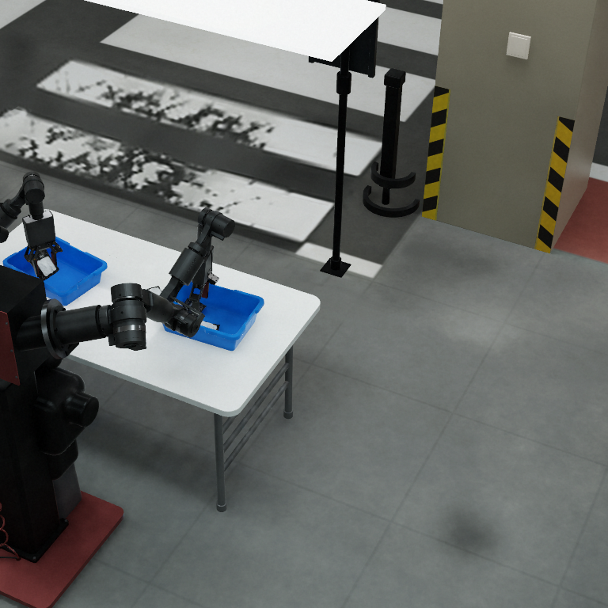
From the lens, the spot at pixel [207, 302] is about 13.3 feet away.
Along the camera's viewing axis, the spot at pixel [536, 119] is 16.1 feet out.
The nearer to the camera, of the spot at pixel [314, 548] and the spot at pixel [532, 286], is the spot at pixel [314, 548].
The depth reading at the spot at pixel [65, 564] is 12.6 feet.
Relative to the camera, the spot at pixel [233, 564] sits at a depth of 12.8 feet.
